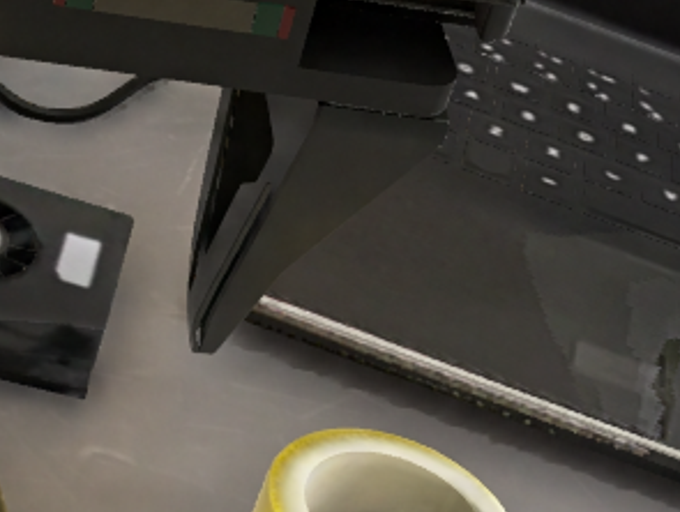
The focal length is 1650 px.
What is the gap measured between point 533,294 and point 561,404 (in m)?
0.047

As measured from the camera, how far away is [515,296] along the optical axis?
433 mm

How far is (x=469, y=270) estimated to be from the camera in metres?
0.437

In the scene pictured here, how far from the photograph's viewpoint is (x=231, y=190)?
0.300 meters

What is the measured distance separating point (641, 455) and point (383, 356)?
0.066 metres

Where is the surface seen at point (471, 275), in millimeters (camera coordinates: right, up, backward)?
(34, -5, -435)

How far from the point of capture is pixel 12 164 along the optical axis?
44.0cm

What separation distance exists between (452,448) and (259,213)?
0.470 feet

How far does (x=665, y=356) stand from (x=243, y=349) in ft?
0.368

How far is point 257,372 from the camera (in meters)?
0.395

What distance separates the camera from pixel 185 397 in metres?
0.378

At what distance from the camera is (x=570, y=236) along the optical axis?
47.0 cm

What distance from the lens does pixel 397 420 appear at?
397 millimetres

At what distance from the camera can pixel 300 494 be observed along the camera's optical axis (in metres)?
0.297

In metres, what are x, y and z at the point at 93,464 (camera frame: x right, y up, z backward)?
(-0.052, -0.044, -0.348)

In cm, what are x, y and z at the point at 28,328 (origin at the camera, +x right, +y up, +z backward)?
(-6.9, -1.6, -36.3)
